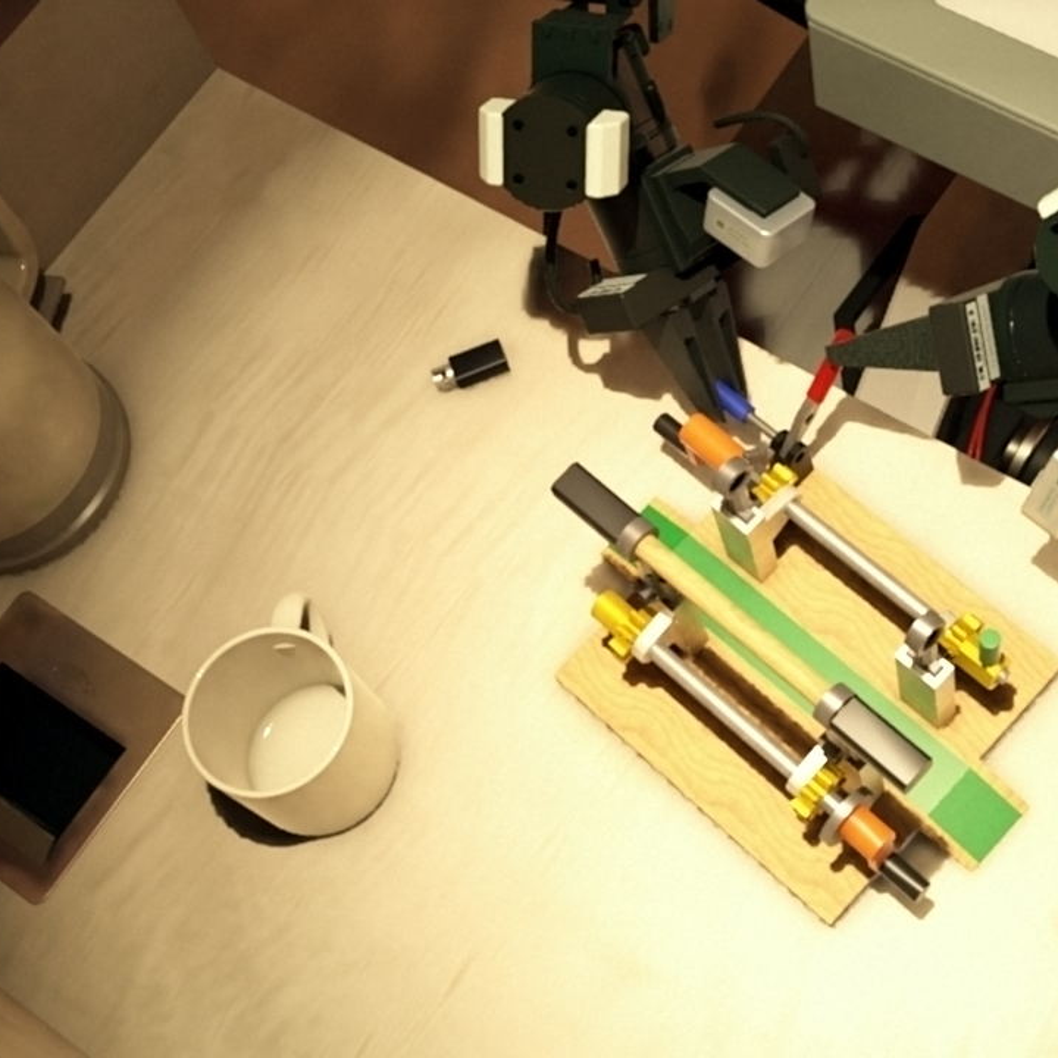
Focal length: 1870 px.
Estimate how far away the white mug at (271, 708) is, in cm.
101.2
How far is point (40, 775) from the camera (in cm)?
111.4
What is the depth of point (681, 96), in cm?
187.7
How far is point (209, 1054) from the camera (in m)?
0.973
